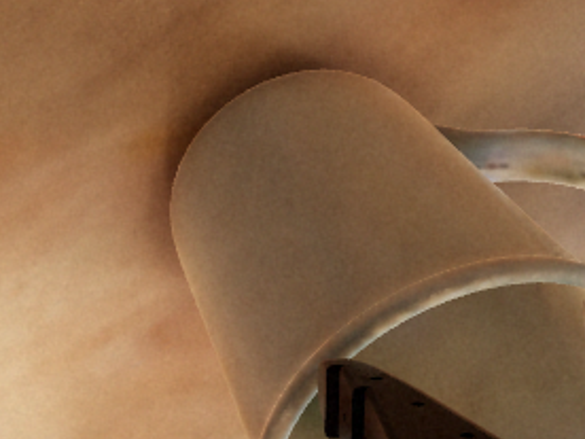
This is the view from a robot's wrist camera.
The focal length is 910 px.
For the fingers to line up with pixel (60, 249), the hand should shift 4 cm left.
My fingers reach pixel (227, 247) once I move 1 cm right, 1 cm up and 5 cm forward.
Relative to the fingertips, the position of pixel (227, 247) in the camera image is higher.
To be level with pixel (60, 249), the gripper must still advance 10 cm.
